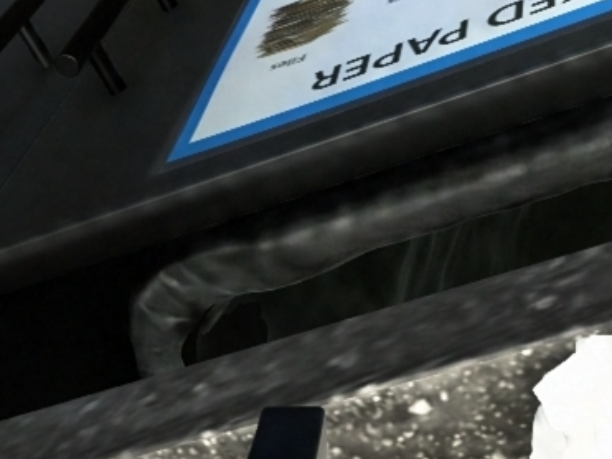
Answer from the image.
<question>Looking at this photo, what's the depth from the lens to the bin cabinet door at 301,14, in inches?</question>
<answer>25.2 in</answer>
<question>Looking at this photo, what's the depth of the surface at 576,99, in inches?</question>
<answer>19.1 in</answer>
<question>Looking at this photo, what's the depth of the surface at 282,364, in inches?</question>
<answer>14.5 in</answer>
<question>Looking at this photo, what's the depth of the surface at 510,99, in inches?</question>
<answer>19.3 in</answer>
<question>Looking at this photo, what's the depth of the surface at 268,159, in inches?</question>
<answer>20.6 in</answer>
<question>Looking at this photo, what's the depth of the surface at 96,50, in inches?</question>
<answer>25.9 in</answer>
